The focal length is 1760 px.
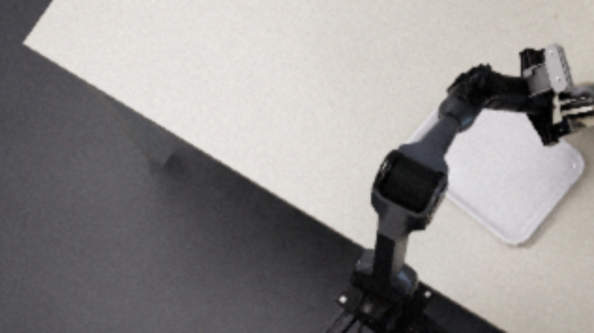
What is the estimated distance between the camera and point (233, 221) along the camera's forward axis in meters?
3.724

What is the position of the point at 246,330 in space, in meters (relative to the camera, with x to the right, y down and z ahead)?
(-0.105, 0.341, 3.655)

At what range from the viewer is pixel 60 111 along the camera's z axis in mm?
3852

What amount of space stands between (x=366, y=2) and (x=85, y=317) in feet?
3.531

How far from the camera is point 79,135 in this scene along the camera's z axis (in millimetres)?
3830

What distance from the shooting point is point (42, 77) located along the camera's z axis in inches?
152.77

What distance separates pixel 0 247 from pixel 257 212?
0.556 meters

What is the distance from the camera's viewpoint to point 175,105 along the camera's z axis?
302.0cm

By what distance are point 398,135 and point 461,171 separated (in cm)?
12.6

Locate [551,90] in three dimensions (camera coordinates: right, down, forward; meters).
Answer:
(0.401, -0.120, 2.753)

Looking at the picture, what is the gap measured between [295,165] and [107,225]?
2.977ft

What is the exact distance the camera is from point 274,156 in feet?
9.740

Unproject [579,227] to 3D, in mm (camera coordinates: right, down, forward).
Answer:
(463, 100, 2856)

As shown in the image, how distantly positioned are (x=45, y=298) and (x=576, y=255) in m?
1.337

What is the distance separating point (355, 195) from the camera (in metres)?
2.929

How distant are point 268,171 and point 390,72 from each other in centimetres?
26.7

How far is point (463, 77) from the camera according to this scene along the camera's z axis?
8.762ft

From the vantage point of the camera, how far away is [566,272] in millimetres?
2839
